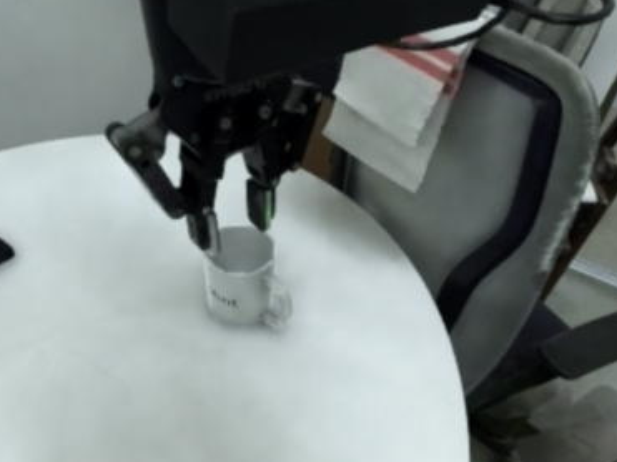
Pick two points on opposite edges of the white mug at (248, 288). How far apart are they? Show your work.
Actual span ≈ 12.4 cm
Endpoints: (242, 224), (252, 325)
Span in the image = √((252 - 242)² + (325 - 224)²) = 101 px
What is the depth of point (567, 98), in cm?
31.4
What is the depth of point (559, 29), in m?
1.14
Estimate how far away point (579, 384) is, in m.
1.27
